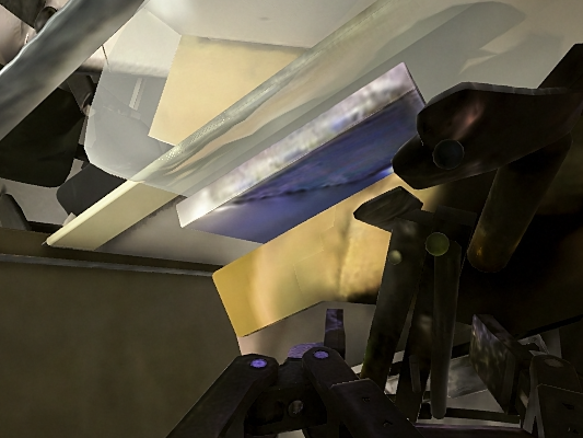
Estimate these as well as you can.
The photo places the point at (447, 271) at a depth of eleven centimetres.
The 3D distance between the point at (504, 406) and the point at (567, 241) comes to seven centimetres.
From the lens, the point at (488, 352) is about fourteen centimetres away.
Of the point at (259, 303) and the point at (504, 406), the shallower in depth is the point at (504, 406).
Looking through the camera, the point at (541, 307) is about sixteen centimetres away.
The camera is separated from the point at (403, 272) by thirteen centimetres.
Taking depth into account, the point at (447, 271) and the point at (259, 303) are fourteen centimetres apart.
